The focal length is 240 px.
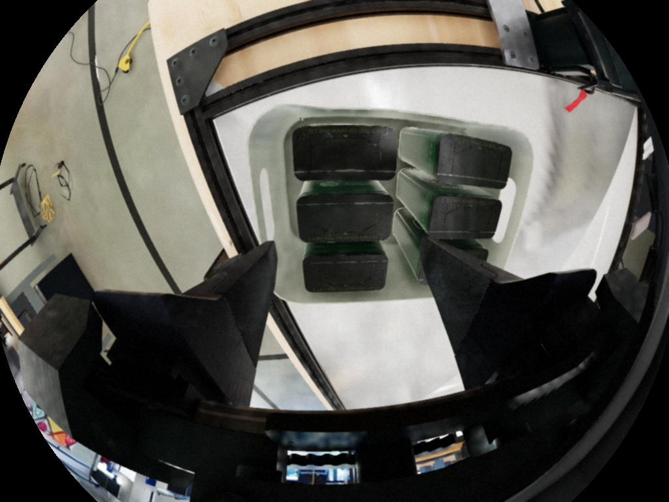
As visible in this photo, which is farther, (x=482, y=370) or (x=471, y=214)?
(x=471, y=214)

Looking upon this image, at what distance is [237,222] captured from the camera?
0.694ft

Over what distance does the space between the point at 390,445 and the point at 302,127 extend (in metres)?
0.132

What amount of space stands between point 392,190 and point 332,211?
10.0 centimetres

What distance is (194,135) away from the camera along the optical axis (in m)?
0.167

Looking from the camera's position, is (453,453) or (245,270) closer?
(245,270)

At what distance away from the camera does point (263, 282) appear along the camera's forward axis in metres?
0.089

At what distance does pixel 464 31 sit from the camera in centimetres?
13.3

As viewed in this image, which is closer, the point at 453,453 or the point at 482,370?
the point at 482,370

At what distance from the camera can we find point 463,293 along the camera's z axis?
7.6cm

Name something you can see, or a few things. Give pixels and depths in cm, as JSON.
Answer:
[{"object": "rectangular box", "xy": [494, 163], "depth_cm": 12.2}, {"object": "spice tin", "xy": [362, 147], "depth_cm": 11.9}]

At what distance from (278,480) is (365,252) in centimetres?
14.0

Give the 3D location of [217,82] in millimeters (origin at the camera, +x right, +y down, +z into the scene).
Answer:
(-107, -154, 160)

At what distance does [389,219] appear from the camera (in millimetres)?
142

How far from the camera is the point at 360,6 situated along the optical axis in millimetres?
116

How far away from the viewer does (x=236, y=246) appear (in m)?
0.224

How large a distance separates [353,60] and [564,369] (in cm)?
21.6

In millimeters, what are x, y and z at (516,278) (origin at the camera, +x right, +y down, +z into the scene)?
(60, 9, 62)
